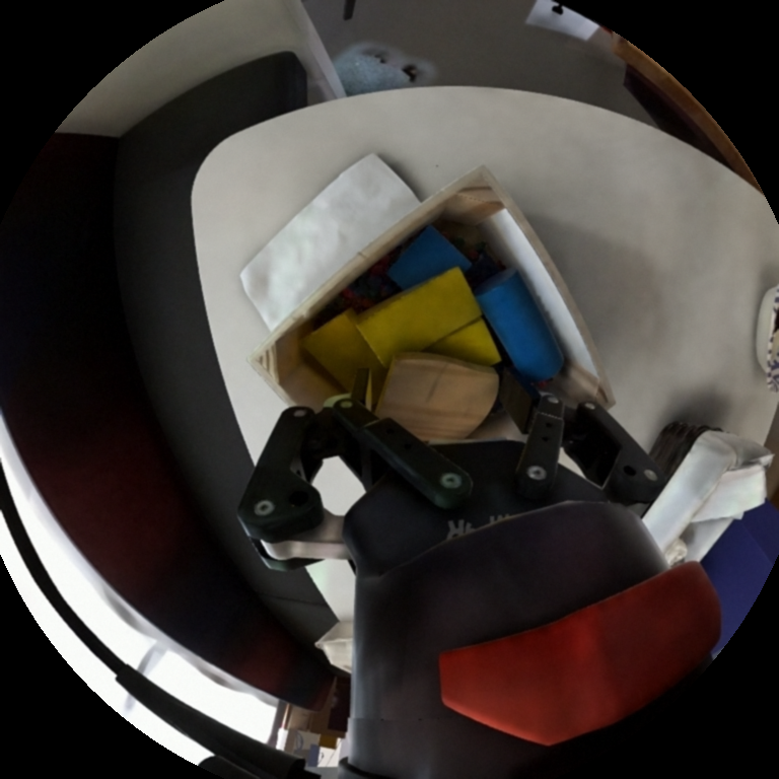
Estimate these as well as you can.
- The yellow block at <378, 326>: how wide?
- ~0.030 m
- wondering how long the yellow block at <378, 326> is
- ~0.060 m
